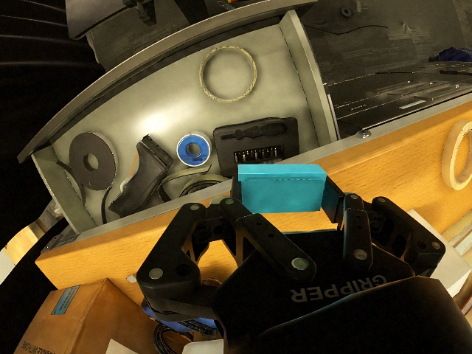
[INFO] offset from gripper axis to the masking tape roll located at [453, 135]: 24.6 cm right and 5.4 cm up
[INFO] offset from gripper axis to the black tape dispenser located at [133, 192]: 20.6 cm left and 8.0 cm down
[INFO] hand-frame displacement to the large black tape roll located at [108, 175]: 26.8 cm left, 6.0 cm down and 15.8 cm forward
